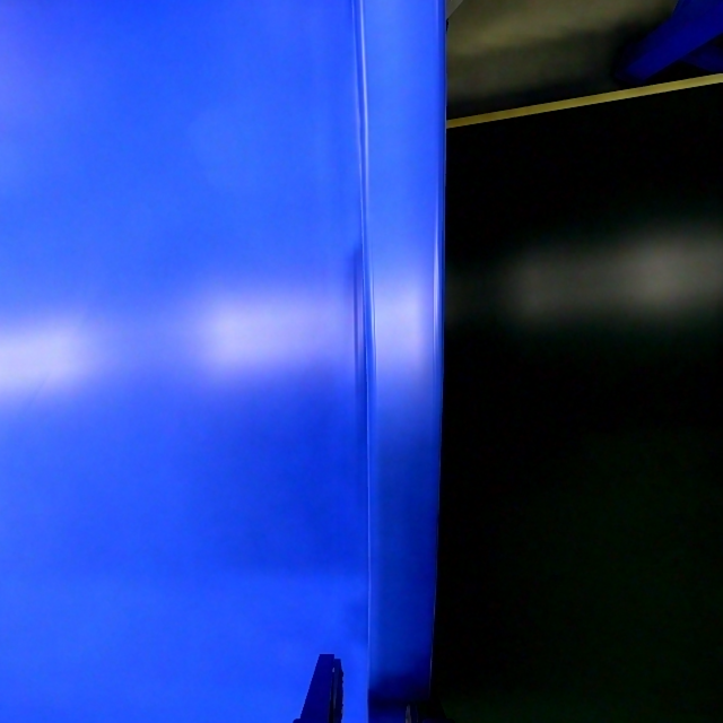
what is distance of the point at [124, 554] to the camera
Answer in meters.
0.188 m
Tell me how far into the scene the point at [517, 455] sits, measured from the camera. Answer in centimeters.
29.1 cm
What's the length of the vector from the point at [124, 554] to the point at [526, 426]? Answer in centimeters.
20.2 cm
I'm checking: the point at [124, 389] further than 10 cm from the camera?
Yep
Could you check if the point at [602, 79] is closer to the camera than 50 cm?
Nope
